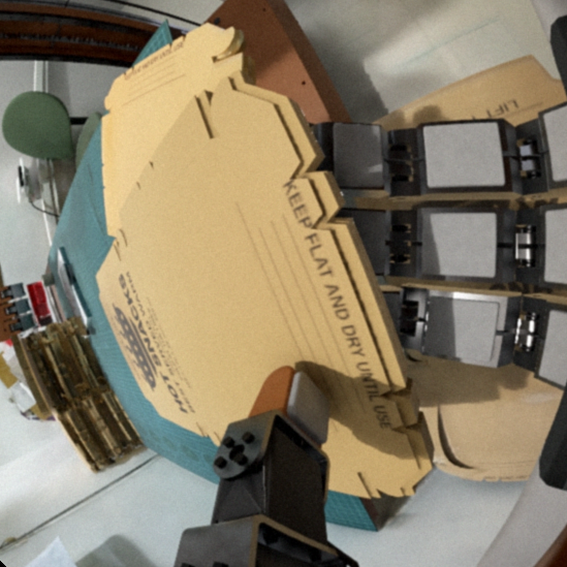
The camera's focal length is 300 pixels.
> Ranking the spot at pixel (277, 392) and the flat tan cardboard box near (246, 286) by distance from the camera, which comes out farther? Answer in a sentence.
Seen from the camera, of the spot at pixel (277, 392) and the flat tan cardboard box near (246, 286) the further one is the flat tan cardboard box near (246, 286).
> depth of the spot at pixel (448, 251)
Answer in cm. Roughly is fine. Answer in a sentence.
Along the camera's viewing axis, the spot at pixel (448, 251) is 11 centimetres out.
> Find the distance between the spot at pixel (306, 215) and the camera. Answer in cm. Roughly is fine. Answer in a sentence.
From the lens, the spot at pixel (306, 215) is about 10 centimetres away.
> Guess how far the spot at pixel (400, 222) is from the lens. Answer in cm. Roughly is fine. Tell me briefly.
The spot at pixel (400, 222) sits 13 centimetres from the camera.
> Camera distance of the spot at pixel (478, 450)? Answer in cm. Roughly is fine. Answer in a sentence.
The camera is separated from the spot at pixel (478, 450) by 23 centimetres.
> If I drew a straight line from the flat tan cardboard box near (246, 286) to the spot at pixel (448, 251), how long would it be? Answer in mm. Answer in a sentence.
The distance of the flat tan cardboard box near (246, 286) from the spot at pixel (448, 251) is about 89 millimetres.
